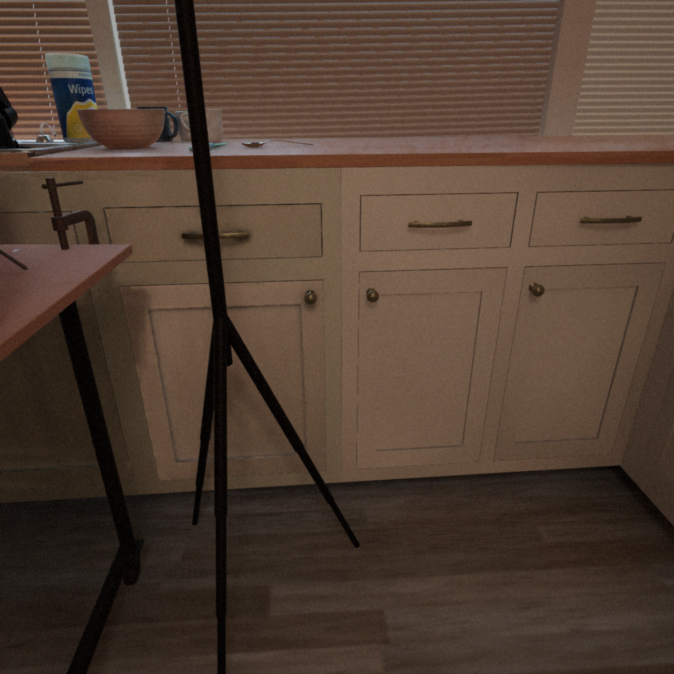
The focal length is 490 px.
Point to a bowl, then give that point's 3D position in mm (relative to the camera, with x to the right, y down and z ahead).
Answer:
(113, 126), at (-496, -468, 1084)

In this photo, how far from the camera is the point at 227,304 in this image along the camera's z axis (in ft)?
3.584

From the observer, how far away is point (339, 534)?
1.249m

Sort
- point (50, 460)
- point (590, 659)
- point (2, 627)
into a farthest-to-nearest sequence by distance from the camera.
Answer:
1. point (50, 460)
2. point (2, 627)
3. point (590, 659)

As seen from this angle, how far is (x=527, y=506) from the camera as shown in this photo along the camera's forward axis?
1335 mm

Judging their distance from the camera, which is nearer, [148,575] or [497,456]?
[148,575]

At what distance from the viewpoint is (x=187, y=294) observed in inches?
42.33

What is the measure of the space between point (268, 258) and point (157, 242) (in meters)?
0.232

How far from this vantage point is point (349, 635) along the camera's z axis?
1009 millimetres

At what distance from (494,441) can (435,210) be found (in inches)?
25.70

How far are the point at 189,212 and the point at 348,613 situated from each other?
915 millimetres

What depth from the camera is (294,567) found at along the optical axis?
1160 millimetres

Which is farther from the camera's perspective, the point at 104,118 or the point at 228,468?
the point at 228,468

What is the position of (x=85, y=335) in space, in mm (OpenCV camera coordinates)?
(-566, -4, 1096)

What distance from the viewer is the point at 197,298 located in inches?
42.55

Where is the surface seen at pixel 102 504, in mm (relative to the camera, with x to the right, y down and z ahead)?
(-650, 463, 1351)

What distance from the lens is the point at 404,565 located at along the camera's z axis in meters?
1.163

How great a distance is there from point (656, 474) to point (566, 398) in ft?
0.932
